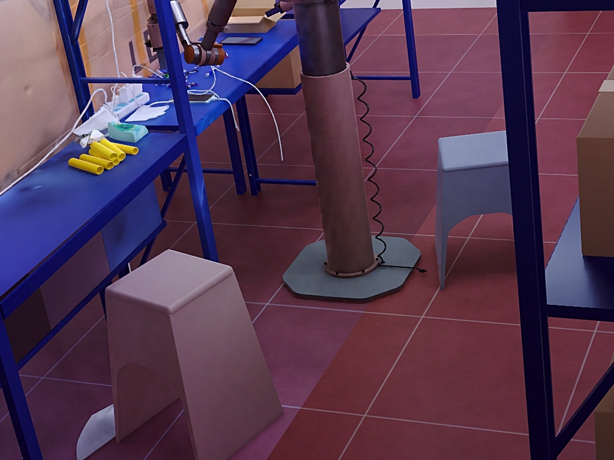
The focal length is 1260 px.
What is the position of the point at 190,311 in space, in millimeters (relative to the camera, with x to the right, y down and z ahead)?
(-336, 237, 3655)

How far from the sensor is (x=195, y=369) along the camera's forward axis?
3.69 meters

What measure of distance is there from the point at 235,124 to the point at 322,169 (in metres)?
0.38

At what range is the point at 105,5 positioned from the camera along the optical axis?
4.34 m

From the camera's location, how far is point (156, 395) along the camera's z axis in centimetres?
407.9

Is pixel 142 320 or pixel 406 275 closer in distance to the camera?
pixel 142 320

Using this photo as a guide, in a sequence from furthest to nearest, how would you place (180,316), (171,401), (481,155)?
1. (481,155)
2. (171,401)
3. (180,316)

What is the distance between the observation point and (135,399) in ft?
13.13

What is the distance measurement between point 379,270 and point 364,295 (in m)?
0.19

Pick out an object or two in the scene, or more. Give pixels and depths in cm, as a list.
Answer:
- green tissue pack [114,130]: 412.1 cm
- stool [488,191]: 443.2 cm
- phone [235,42]: 486.4 cm

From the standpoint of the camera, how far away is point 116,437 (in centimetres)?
397.9

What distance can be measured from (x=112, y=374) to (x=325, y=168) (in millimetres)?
1144

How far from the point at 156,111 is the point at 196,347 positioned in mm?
998

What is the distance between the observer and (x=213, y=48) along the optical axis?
4122 millimetres

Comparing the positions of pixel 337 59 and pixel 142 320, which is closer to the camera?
pixel 142 320

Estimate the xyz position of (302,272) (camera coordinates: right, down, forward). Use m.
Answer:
(-0.017, 0.163, 4.789)

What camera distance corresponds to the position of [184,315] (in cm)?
363.6

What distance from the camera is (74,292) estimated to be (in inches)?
150.36
